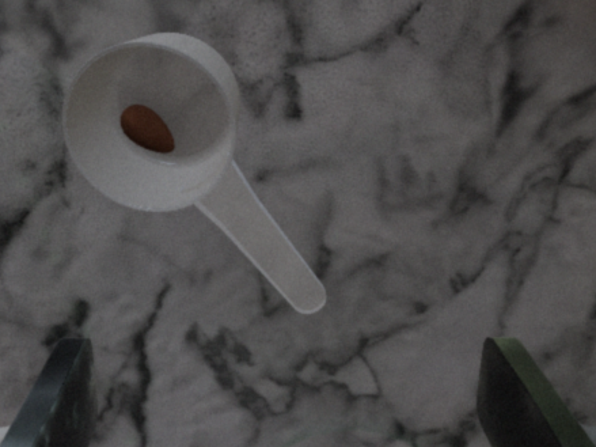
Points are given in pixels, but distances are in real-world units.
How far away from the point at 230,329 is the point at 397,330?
0.06 metres

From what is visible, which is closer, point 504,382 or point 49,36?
point 504,382

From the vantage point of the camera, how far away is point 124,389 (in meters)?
0.25

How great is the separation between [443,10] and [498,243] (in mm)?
86

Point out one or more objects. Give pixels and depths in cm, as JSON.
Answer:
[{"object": "small plastic scoop", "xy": [192, 101], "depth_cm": 21.4}, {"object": "almond", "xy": [141, 124], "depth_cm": 20.7}]

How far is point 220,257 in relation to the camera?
0.23 metres

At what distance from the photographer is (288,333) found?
0.25 meters

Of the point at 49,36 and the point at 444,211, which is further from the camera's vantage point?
the point at 444,211

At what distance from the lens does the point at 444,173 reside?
0.23m

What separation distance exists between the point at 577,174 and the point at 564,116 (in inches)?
0.87

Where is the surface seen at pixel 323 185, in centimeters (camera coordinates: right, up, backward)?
(0.9, 1.3, -22.7)

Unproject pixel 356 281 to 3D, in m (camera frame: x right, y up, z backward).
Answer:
(0.022, -0.022, -0.241)

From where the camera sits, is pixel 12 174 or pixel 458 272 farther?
pixel 458 272

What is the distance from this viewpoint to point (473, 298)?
245 millimetres

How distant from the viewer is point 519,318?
0.25 metres

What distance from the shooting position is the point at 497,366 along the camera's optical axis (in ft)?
0.44

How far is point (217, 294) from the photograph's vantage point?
24.0 centimetres

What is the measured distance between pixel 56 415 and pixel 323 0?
0.15m
